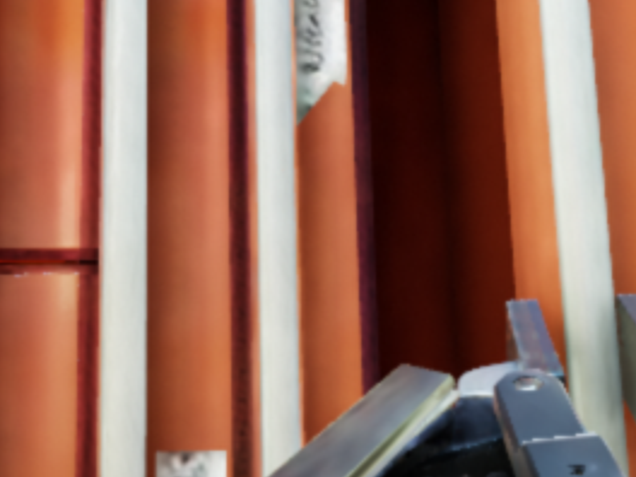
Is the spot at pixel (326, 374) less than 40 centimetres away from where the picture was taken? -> yes
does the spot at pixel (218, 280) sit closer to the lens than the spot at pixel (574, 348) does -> no
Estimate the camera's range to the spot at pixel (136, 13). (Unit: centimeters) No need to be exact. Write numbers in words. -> twenty-four centimetres
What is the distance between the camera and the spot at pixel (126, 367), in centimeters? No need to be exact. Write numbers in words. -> twenty-three centimetres
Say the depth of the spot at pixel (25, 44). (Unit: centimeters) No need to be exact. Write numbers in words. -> twenty-five centimetres
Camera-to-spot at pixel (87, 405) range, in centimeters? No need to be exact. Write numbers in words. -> twenty-four centimetres
